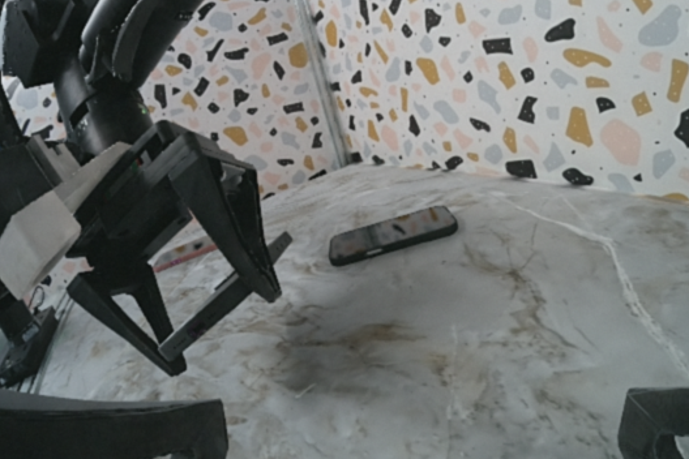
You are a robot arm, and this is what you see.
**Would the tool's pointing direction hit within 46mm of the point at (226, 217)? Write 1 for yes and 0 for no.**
0

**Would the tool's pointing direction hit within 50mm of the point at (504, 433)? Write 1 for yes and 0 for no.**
0

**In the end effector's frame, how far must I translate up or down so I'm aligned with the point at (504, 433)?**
down 68mm

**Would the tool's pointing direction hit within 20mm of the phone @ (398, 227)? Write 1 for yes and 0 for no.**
0

